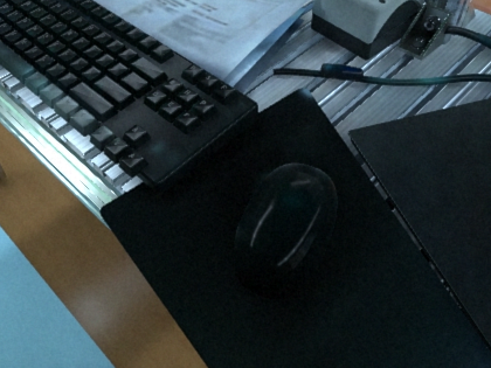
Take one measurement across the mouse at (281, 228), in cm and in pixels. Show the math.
Actual size ≈ 5.8 cm
Edge pixels: (243, 213), (327, 247)
Apparent size = √((327 − 243)² + (247 − 213)²) = 91 px
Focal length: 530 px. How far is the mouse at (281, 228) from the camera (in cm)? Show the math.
Distance = focal length × actual size ÷ apparent size = 530 × 5.8 ÷ 91 = 33.8 cm
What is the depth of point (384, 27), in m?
0.487
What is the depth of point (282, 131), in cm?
44.0
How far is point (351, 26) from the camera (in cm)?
49.2
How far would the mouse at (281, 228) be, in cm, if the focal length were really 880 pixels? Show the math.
Distance = focal length × actual size ÷ apparent size = 880 × 5.8 ÷ 91 = 56.1 cm
